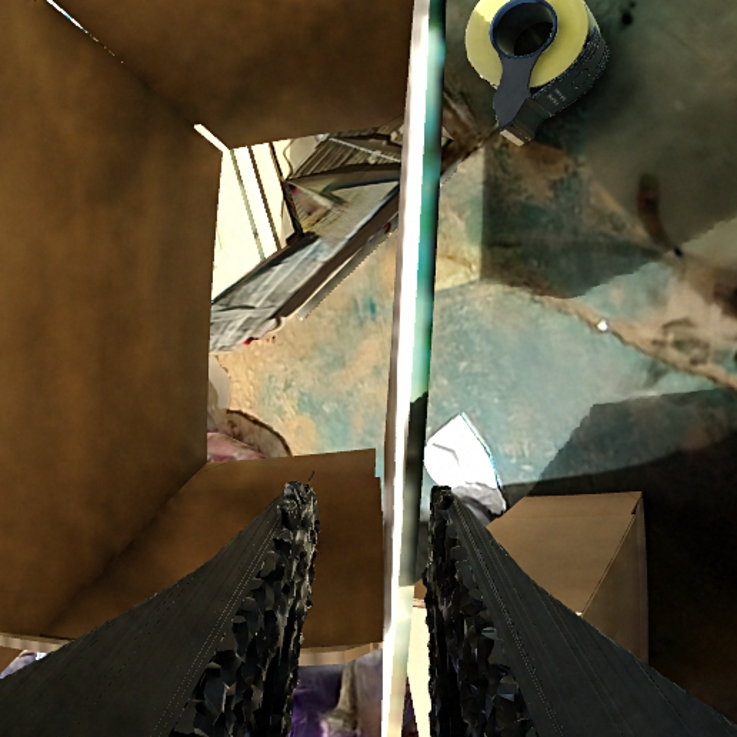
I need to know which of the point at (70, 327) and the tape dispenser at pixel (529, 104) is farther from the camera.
the tape dispenser at pixel (529, 104)
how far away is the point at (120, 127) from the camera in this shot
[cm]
23.6 cm
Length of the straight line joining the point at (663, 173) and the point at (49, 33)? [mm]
534 mm
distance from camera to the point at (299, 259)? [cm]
59.1 cm
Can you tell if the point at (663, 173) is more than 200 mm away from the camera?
yes
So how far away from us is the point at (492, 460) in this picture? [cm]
63.9 cm
